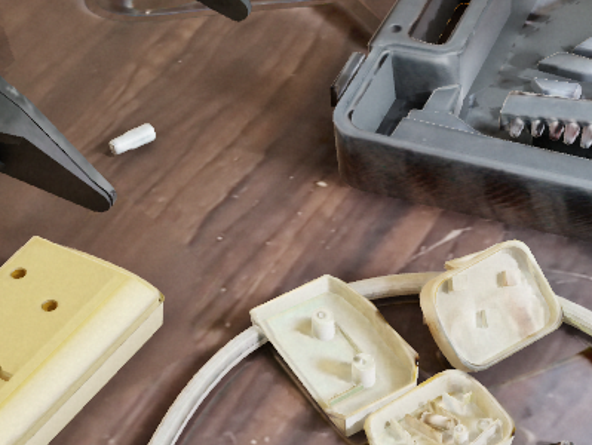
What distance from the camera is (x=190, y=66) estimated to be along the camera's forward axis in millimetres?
915

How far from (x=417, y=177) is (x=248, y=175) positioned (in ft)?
0.251

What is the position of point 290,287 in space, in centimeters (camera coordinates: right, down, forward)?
(-0.2, 2.6, 80.2)

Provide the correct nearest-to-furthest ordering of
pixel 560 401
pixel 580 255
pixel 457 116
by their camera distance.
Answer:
pixel 560 401 < pixel 580 255 < pixel 457 116

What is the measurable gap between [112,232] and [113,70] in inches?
4.37

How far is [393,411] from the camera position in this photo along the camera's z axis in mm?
739

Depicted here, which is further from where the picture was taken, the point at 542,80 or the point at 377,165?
the point at 542,80

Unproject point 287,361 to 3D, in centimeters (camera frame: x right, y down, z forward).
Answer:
(-0.3, 5.3, 76.0)

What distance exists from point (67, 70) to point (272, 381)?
0.730ft

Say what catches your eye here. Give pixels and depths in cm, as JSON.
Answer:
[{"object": "cream plastic casing", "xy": [459, 429], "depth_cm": 73.0}]

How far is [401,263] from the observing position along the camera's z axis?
2.655ft

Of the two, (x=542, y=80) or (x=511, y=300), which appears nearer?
(x=511, y=300)

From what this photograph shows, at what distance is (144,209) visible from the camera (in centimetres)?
84.2

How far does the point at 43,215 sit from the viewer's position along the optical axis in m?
0.842

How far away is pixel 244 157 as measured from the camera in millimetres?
864

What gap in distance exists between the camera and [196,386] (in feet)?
2.465

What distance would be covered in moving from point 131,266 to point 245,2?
0.244m

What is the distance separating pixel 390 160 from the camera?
2.704 ft
